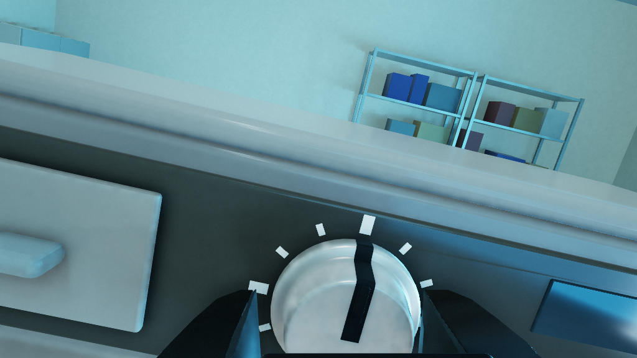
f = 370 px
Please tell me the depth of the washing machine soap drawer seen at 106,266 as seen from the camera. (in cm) 12.0
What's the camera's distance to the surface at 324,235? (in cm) 12.3
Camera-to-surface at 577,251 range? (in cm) 12.9
